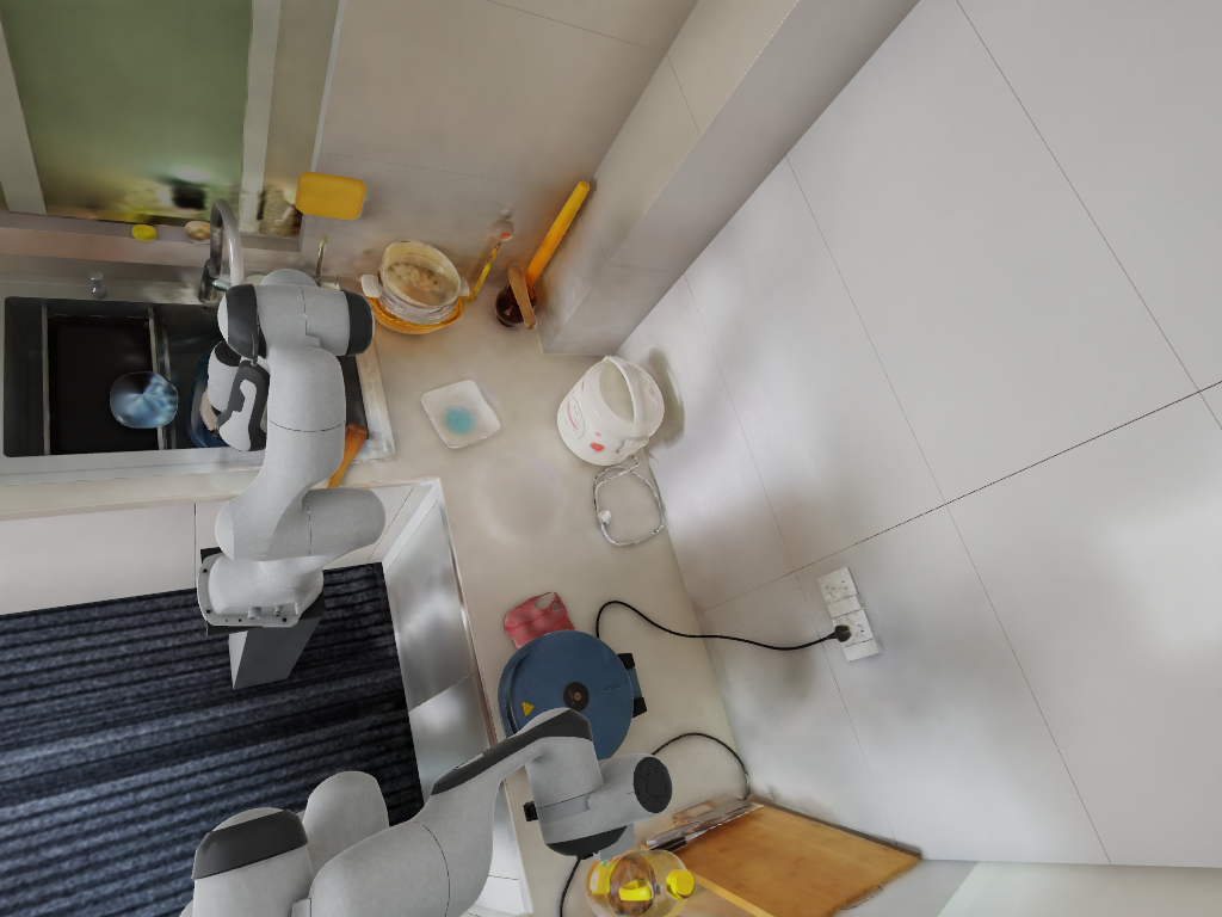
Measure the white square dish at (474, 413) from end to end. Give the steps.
Real size: about 16.3 cm
Edges: (447, 385), (475, 441)
Apparent size = sqrt((475 - 447)^2 + (441 - 385)^2) = 63 px
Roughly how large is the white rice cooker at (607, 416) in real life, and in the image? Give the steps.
Real size: about 27.9 cm
Edges: (577, 454), (645, 372)
Apparent size = sqrt((645 - 577)^2 + (454 - 372)^2) = 107 px
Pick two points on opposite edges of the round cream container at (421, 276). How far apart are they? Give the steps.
Real size: about 19.6 cm
Edges: (383, 276), (459, 276)
Apparent size = 459 - 383 = 76 px
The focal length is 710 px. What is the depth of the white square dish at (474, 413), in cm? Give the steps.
Depth = focal length * real size / apparent size = 710 * 16.3 / 63 = 183.7 cm
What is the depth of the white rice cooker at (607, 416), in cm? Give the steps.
Depth = focal length * real size / apparent size = 710 * 27.9 / 107 = 185.1 cm
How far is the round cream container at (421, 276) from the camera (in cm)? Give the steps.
Depth = focal length * real size / apparent size = 710 * 19.6 / 76 = 183.1 cm
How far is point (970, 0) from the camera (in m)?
1.147
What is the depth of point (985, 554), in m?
1.186
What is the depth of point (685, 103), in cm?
140.9
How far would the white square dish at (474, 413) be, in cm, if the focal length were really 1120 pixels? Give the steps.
Depth = focal length * real size / apparent size = 1120 * 16.3 / 63 = 289.8 cm
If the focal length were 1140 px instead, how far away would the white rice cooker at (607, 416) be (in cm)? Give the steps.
Depth = focal length * real size / apparent size = 1140 * 27.9 / 107 = 297.3 cm
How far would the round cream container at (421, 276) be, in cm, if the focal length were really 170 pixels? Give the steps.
Depth = focal length * real size / apparent size = 170 * 19.6 / 76 = 43.8 cm
